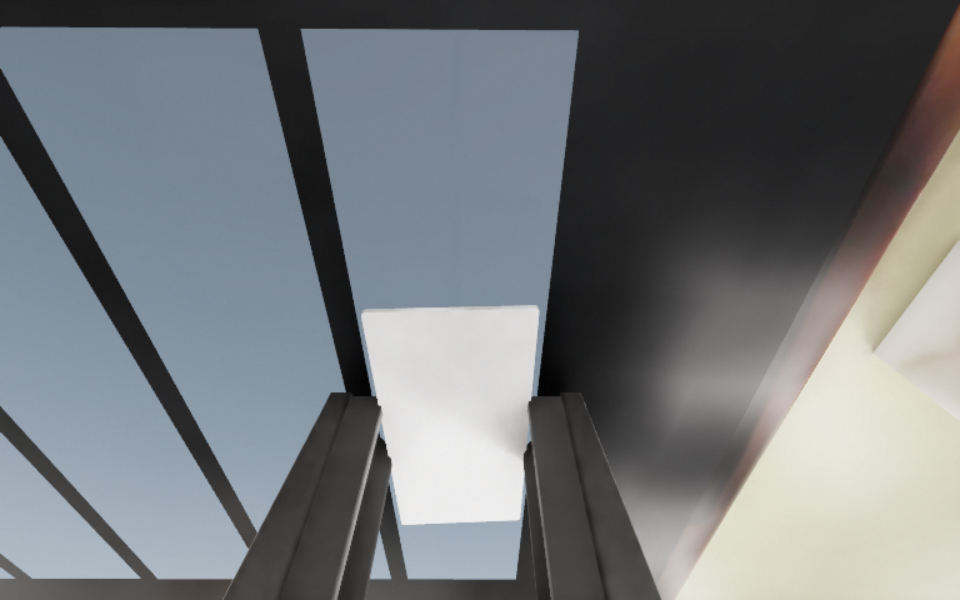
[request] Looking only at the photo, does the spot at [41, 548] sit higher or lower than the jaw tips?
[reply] Lower.
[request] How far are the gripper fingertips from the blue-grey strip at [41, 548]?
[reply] Roughly 15.8 cm.
